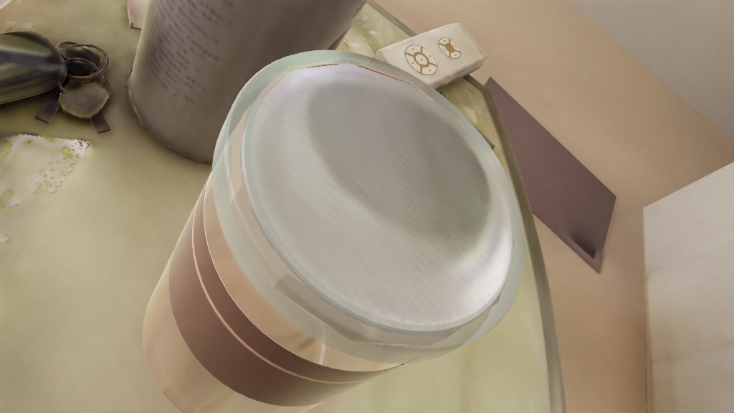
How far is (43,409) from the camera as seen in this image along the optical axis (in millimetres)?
227

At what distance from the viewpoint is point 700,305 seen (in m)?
1.64

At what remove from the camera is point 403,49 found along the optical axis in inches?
17.99

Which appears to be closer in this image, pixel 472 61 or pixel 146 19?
pixel 146 19

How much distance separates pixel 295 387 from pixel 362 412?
133mm

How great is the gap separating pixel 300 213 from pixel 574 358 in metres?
1.60

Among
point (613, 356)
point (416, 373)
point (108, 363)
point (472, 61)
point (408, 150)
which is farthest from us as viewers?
point (613, 356)

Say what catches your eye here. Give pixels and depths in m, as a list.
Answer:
- clear jar [385,201]: 0.159 m

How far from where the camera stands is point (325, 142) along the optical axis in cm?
15.9

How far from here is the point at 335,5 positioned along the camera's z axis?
9.16 inches

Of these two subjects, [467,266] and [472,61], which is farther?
[472,61]

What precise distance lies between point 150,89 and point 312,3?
0.12 metres

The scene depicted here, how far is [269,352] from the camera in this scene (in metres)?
0.16

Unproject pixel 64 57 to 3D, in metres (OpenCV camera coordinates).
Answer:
(-0.175, -0.086, 0.302)

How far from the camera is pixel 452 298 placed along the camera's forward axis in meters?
0.15

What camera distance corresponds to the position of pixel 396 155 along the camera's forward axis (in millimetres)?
172

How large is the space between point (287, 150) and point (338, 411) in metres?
0.19

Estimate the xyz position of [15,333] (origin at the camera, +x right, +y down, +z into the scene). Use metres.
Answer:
(-0.158, 0.057, 0.234)
